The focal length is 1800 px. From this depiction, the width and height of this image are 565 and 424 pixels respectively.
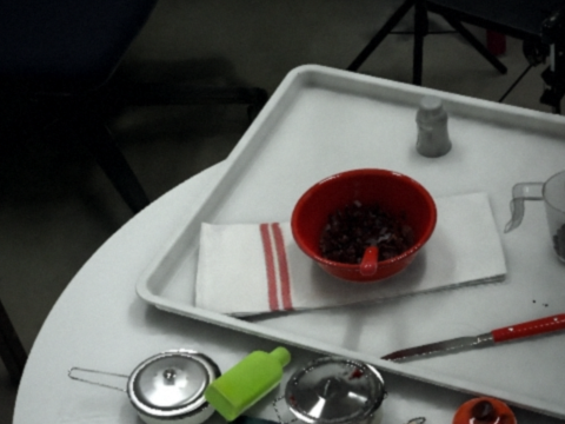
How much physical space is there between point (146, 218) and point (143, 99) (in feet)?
3.827

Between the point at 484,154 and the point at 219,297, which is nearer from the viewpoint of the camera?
the point at 219,297

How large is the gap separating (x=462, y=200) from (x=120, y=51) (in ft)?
3.574

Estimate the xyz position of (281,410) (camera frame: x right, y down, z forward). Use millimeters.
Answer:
(-1, 209, 1893)

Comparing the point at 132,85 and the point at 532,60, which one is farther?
the point at 132,85

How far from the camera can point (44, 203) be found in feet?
10.846

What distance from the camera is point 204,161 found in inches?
131.61

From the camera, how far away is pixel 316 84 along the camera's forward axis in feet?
7.489

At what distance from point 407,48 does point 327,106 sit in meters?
1.305

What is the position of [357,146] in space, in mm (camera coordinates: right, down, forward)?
(91, -80, 2190)

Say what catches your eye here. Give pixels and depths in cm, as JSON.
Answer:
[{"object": "red bowl", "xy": [413, 193], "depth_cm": 203.7}, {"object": "green bottle", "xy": [243, 384], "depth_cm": 187.0}]

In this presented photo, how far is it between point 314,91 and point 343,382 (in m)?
0.539

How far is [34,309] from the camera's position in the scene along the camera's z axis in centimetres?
310.0

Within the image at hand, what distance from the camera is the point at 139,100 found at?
10.780ft

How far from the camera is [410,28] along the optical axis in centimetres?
357.9

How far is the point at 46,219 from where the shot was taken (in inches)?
128.77

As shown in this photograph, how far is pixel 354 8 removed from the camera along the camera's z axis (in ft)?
11.975

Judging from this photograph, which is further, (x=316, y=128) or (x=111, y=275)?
(x=316, y=128)
